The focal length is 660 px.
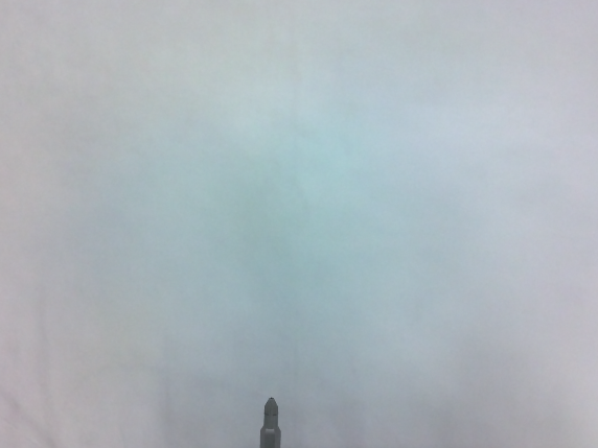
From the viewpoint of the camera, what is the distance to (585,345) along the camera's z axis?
16.3 cm

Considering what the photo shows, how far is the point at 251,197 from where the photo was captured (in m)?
0.18

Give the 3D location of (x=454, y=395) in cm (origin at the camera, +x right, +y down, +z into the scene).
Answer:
(4.2, 4.7, 18.1)

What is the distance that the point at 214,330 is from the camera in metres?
0.20

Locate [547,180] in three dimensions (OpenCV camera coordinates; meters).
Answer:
(0.058, -0.010, 0.154)

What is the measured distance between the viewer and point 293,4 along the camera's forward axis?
16.3cm

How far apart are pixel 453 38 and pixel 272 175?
0.06m

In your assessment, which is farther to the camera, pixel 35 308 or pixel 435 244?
pixel 35 308

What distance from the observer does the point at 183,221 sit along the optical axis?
0.20 metres

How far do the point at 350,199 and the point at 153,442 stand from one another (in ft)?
0.40

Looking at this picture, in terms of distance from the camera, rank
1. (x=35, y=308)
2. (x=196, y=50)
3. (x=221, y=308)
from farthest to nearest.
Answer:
(x=35, y=308), (x=221, y=308), (x=196, y=50)

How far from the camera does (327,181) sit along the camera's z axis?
17.5cm

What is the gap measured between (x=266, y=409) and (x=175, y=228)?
75 millimetres

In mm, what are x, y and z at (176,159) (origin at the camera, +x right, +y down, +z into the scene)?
(-36, -19, 191)

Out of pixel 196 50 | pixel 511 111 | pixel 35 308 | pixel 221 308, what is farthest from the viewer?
pixel 35 308

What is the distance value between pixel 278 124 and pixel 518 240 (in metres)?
0.07

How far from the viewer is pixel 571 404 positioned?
0.17m

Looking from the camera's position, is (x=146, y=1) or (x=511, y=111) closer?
(x=511, y=111)

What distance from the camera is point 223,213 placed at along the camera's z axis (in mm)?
190

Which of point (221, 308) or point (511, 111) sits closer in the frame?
point (511, 111)

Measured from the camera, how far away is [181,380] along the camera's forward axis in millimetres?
217

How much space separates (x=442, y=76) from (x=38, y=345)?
0.17 m

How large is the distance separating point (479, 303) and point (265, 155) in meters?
0.07
